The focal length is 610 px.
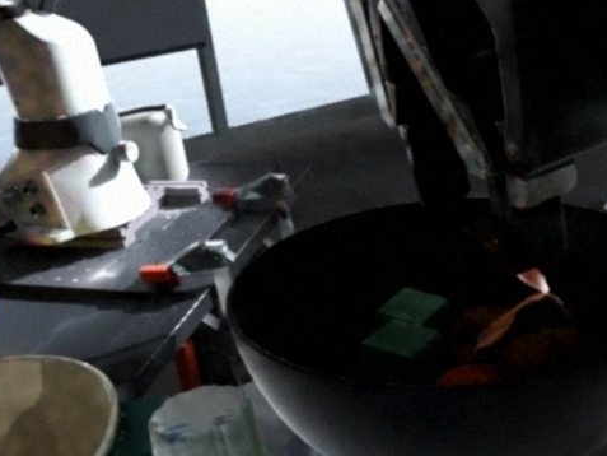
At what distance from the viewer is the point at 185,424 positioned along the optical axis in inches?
4.29

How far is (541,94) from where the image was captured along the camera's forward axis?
150 mm

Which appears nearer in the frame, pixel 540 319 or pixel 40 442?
pixel 40 442

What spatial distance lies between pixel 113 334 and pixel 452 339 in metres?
0.443

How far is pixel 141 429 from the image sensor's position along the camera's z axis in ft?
0.594

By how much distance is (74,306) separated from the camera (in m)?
0.692

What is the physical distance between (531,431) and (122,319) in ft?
1.810

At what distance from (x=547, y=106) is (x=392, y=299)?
0.508 feet

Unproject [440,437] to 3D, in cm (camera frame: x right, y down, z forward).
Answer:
(3.9, 6.0, 16.9)

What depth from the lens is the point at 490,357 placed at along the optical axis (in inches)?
10.13

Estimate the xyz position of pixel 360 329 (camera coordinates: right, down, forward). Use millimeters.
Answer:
(29, 52, 309)

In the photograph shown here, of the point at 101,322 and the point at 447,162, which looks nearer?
the point at 447,162

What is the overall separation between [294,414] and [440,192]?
0.120 meters

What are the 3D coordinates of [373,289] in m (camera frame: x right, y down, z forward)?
(0.037, 0.033, 0.318)

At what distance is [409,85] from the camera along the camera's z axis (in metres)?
0.258

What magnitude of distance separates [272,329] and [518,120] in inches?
6.13

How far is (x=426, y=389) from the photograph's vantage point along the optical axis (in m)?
0.162

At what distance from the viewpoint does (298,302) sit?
296mm

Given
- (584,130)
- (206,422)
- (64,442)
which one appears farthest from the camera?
(64,442)

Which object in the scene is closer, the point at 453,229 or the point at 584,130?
the point at 584,130

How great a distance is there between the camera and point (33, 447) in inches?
9.53

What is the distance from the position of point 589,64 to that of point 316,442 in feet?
0.456

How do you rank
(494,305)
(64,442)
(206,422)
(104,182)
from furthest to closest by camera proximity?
(104,182), (494,305), (64,442), (206,422)
